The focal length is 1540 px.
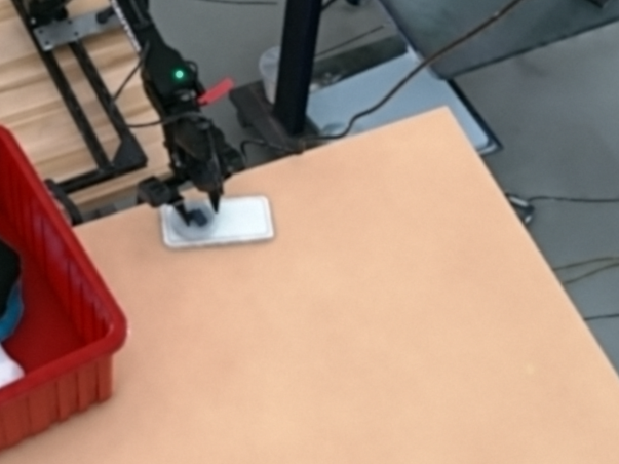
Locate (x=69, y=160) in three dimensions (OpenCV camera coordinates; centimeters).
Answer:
(-41.1, -12.2, 262.1)

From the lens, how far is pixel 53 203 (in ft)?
7.49

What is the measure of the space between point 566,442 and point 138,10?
93.2cm

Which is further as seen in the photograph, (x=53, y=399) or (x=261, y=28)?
(x=261, y=28)

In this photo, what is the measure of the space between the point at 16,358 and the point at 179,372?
0.818 ft

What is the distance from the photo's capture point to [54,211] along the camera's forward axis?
2274mm

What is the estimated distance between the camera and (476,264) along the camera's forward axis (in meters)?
2.53

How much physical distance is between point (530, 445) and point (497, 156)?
1.45m

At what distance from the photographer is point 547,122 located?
3.79 m

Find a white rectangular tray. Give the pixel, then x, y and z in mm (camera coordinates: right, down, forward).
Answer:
(246, 228), at (-103, -6, 2519)

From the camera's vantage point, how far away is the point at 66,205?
253.0 cm

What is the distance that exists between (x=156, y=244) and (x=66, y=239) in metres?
0.27

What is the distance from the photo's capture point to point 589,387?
95.48 inches

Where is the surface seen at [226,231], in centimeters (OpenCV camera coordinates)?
(-13.6, -0.1, 251.2)

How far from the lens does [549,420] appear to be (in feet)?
7.83

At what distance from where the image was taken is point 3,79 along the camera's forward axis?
2.70 metres
